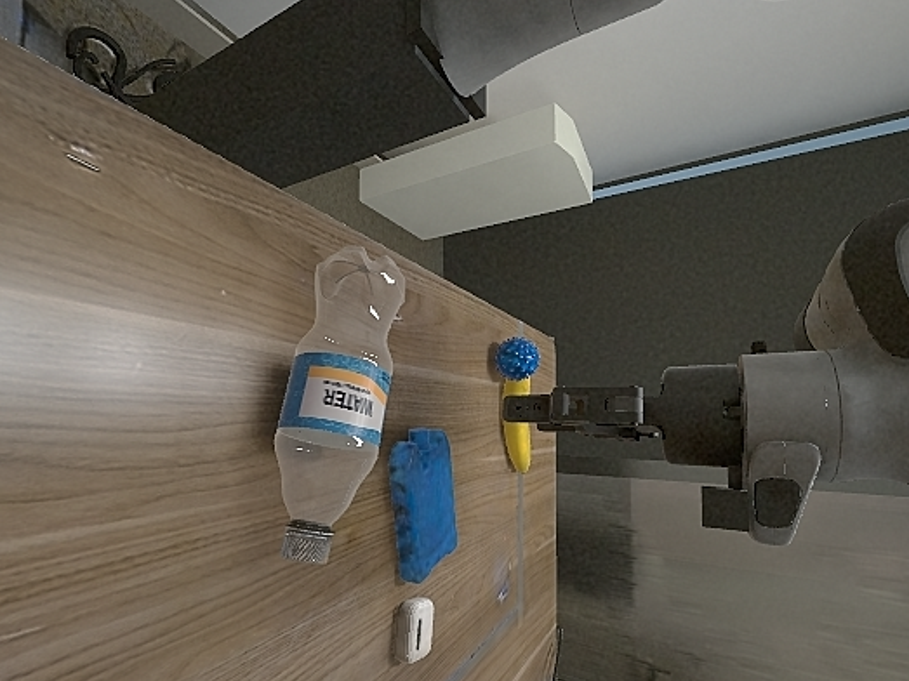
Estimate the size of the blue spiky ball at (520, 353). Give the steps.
Real size ≈ 5.9 cm
Edge pixels: (505, 376), (529, 340)
Apparent size = √((529 - 505)² + (376 - 340)²) = 43 px
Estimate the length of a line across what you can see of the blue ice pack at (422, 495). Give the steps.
Real size ≈ 14.1 cm
Edge pixels: (417, 429), (429, 574)
Apparent size = √((429 - 417)² + (574 - 429)²) = 145 px
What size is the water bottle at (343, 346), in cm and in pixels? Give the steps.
Real size ≈ 18.9 cm
Edge pixels: (311, 531), (361, 246)
Apparent size = √((361 - 311)² + (531 - 246)²) = 289 px
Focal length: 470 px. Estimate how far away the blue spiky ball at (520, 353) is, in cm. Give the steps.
Depth = focal length · real size / apparent size = 470 · 5.9 / 43 = 64.5 cm
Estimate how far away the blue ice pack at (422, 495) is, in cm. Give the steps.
Depth = focal length · real size / apparent size = 470 · 14.1 / 145 = 45.7 cm
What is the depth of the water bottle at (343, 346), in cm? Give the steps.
Depth = focal length · real size / apparent size = 470 · 18.9 / 289 = 30.7 cm
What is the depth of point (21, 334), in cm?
20.3
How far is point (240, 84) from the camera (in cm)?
65.2
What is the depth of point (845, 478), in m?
0.29
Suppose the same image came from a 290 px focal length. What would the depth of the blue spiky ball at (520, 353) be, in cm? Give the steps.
Depth = focal length · real size / apparent size = 290 · 5.9 / 43 = 39.8 cm
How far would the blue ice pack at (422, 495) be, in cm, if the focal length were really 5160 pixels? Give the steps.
Depth = focal length · real size / apparent size = 5160 · 14.1 / 145 = 501.8 cm
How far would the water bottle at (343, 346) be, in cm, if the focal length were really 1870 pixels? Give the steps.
Depth = focal length · real size / apparent size = 1870 · 18.9 / 289 = 122.3 cm
